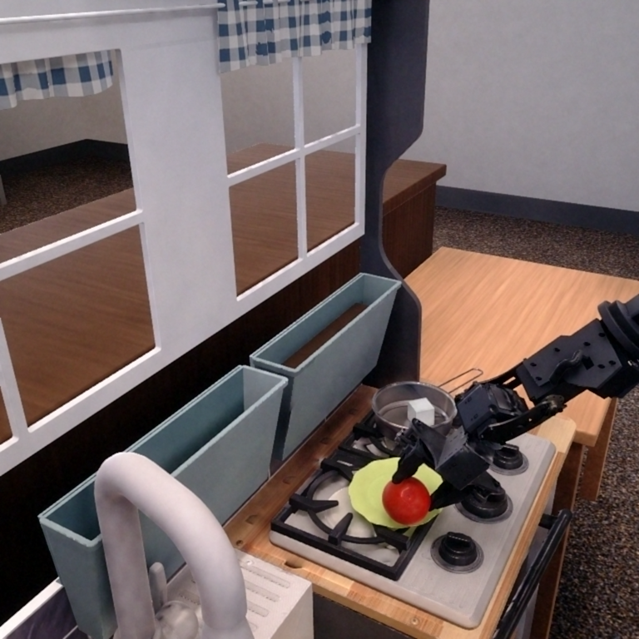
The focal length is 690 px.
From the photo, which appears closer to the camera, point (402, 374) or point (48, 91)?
point (48, 91)

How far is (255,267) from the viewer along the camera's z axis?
944mm

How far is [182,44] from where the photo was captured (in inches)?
20.02

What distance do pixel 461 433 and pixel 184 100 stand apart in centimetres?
35.3

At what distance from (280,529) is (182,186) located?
0.35 metres

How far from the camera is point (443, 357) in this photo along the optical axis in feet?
3.50

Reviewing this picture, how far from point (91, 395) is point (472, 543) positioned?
0.37 meters

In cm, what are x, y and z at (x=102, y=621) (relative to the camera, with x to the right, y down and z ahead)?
(-16.1, 22.5, 51.6)

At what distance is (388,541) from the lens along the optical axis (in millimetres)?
653

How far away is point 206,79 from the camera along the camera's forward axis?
0.54 m

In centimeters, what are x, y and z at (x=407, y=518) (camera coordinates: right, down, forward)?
(8.0, 18.2, 63.4)

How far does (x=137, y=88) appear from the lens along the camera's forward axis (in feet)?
1.57

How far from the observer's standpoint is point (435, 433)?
62.0 centimetres

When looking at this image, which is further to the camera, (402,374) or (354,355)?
(402,374)

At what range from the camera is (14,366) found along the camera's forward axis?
714 mm

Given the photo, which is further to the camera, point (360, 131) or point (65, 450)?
point (360, 131)

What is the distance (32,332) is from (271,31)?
0.43m

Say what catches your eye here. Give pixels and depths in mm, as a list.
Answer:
- stove knob (464,547): 642 mm
- tap lever (182,628): 537 mm
- red tomato (406,500): 632 mm
- faucet (116,487): 414 mm
